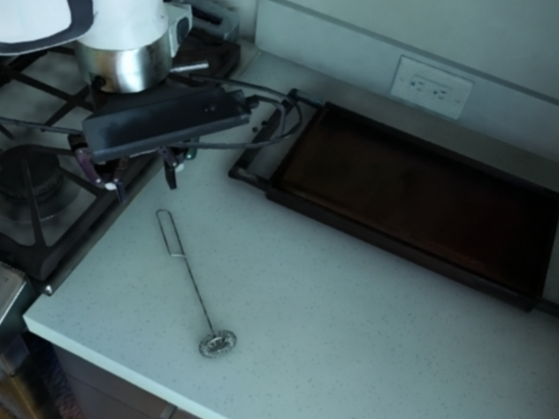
How far into the scene is the wire frother @ [205, 346], counting from the camera? -> The camera is 0.689 m from the wire frother @ [205, 346].
How far into the scene is pixel [82, 138], counting from the camera? -> The camera is 0.624 m from pixel [82, 138].
How far into the scene is pixel [93, 286], counting from the camera? -> The camera is 0.751 m from pixel [93, 286].
How far into the scene is the griddle tray @ [432, 215], counting from the camera? -> The camera is 0.855 m from the griddle tray @ [432, 215].
How far into the scene is pixel [422, 125], counting from the camera? -> The camera is 1.011 m from pixel [422, 125].
How far into the scene is pixel [42, 184], counting from the camera? -> The camera is 0.834 m from pixel [42, 184].
distance camera pixel [182, 95] -> 0.551 m or so.
